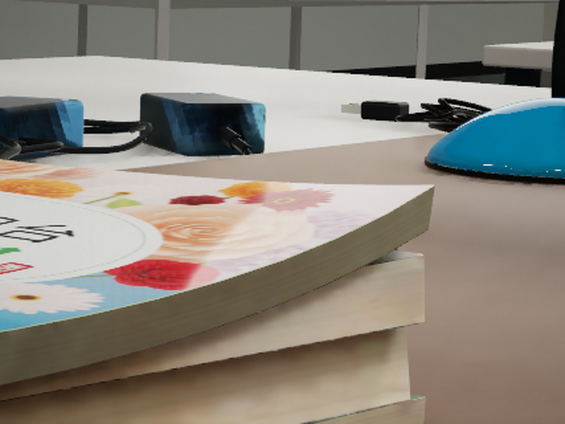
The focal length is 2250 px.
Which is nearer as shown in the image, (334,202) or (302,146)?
(334,202)

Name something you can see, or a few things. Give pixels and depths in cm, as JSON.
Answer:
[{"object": "floral book", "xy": [58, 255], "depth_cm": 45.9}, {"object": "blue desk lamp", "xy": [547, 153], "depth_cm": 110.0}]

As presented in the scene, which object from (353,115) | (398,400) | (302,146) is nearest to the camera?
(398,400)

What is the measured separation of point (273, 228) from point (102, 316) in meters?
0.080

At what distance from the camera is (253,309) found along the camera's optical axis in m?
0.453

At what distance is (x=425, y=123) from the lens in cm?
155.7

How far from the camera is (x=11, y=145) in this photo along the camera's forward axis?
1150 millimetres

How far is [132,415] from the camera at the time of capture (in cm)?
43.9

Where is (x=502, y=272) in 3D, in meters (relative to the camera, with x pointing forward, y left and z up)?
(0.803, -0.078, -0.021)

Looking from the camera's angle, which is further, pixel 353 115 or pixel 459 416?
pixel 353 115

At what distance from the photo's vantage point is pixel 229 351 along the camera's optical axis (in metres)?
0.452

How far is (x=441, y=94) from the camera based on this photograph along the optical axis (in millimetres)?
1854

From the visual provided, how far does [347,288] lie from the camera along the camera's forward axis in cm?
48.4

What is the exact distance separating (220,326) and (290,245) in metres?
0.027

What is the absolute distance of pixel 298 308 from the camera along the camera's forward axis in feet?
1.543

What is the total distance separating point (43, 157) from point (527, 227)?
38.2 cm

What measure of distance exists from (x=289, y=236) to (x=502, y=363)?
6.71 inches

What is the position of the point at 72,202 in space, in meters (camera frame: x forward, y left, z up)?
(0.516, 0.048, 0.002)
